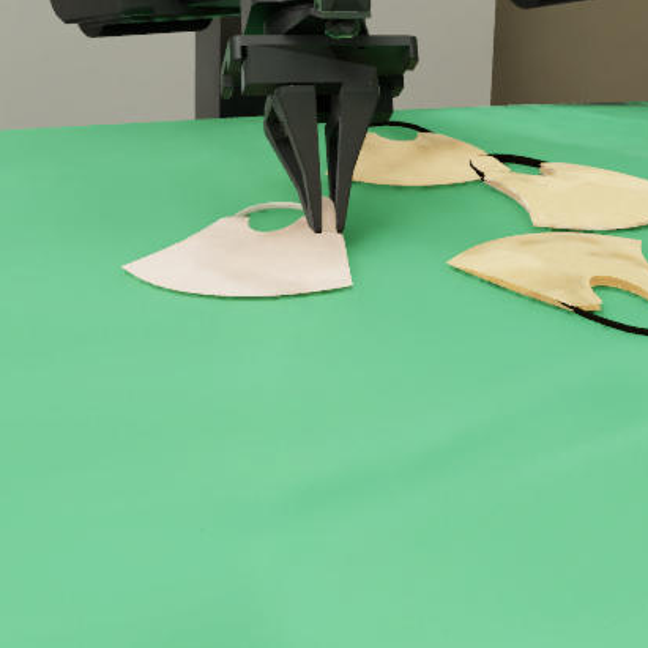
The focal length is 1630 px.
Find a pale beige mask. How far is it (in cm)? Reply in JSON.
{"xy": [201, 268], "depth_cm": 82.5}
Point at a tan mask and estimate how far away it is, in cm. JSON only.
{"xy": [590, 256], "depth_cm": 85.7}
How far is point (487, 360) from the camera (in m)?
0.74
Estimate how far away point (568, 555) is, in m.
0.57
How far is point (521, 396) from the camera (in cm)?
69.8
